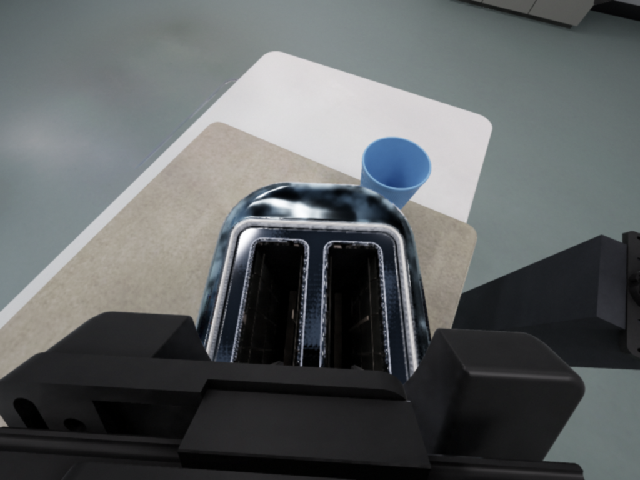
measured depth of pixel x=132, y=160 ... 144.4 cm
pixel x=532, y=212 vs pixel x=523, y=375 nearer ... Pixel x=523, y=375
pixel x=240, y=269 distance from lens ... 16.7 cm
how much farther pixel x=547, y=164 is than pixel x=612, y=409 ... 52.4 cm
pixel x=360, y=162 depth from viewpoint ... 49.3 cm
